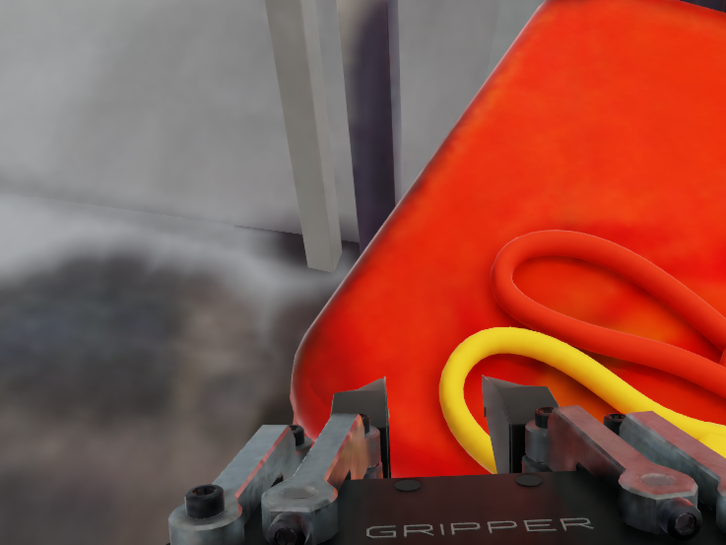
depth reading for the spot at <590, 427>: 5.6 inches
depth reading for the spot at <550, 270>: 11.6 inches
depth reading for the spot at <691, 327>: 10.9 inches
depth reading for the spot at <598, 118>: 13.4 inches
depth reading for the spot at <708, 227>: 11.9 inches
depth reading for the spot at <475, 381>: 10.5 inches
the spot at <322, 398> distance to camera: 10.7 inches
